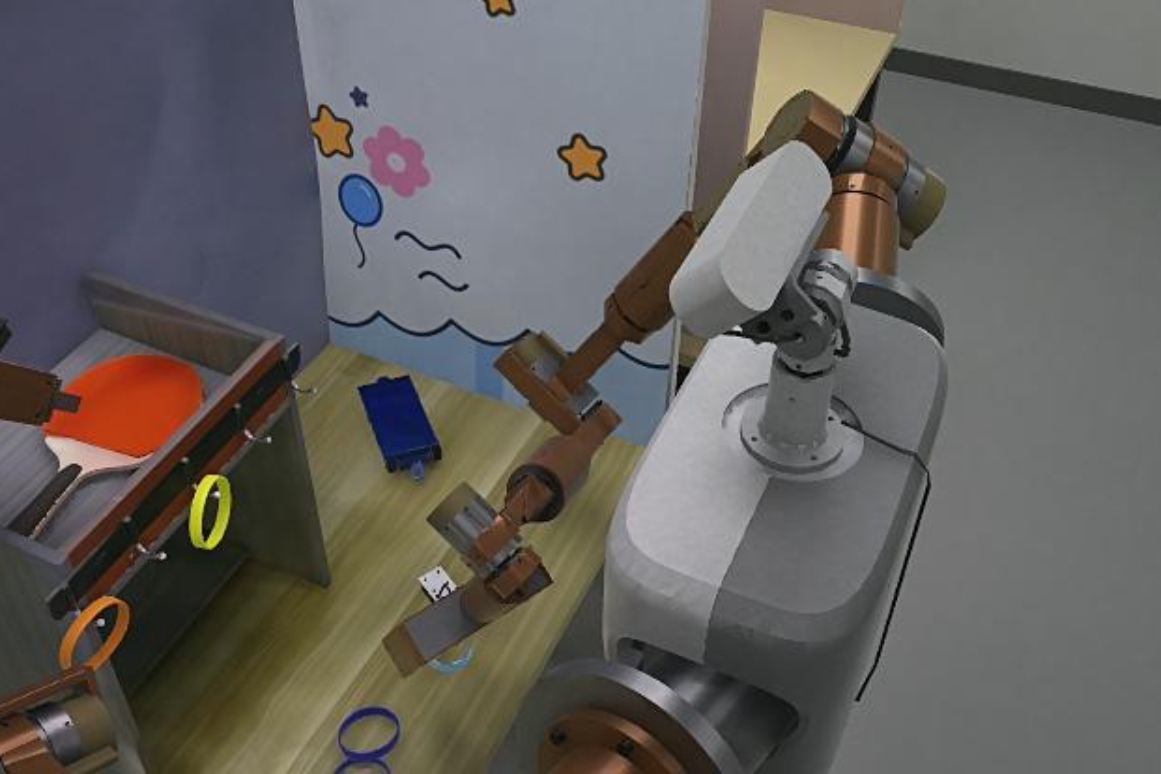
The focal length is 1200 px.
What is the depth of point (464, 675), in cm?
136.7
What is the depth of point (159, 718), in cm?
133.2
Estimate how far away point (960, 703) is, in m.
2.154
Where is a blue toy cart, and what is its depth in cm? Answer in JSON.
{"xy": [402, 402], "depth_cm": 164.6}
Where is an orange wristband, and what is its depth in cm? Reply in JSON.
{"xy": [101, 604], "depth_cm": 103.0}
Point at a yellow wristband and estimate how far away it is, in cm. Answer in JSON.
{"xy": [195, 520], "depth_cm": 111.8}
